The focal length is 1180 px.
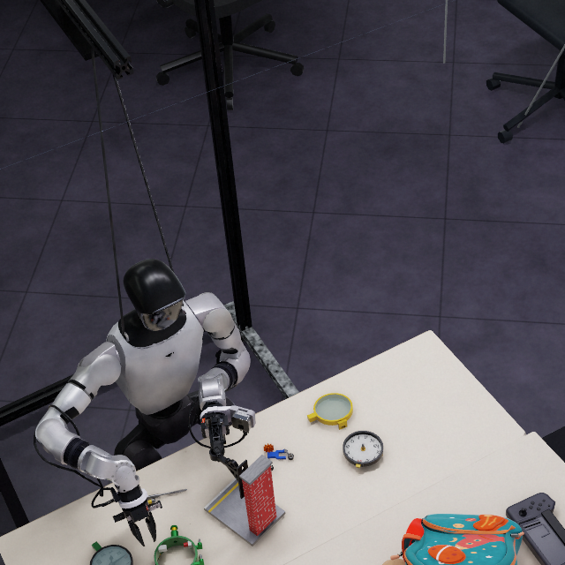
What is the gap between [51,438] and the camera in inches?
99.14

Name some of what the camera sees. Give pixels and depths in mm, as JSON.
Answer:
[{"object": "glass", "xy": [327, 404], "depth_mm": 2875}, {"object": "case", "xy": [176, 539], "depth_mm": 2627}, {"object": "wall", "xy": [253, 512], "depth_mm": 2568}, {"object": "bracket", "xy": [232, 468], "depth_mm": 2565}, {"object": "dial", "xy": [355, 446], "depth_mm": 2788}]

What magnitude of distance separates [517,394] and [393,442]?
3.826ft

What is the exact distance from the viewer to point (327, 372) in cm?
397.0

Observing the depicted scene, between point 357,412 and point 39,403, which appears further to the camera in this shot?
point 39,403

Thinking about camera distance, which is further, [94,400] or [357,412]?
[94,400]

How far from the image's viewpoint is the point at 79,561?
2.631 meters

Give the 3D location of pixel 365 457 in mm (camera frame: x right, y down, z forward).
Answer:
(196, 412, 2763)

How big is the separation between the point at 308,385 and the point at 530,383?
73.2 cm

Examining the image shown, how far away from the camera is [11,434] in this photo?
3866 mm

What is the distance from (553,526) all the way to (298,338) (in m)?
1.633

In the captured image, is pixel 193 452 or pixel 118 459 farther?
pixel 193 452

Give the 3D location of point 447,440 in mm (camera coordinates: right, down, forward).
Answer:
(392, 377, 2800)

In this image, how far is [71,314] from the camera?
422.8cm

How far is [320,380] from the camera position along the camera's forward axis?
394.8cm

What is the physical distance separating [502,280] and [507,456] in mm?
1540

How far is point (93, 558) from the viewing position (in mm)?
2607

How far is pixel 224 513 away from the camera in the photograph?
8.804ft
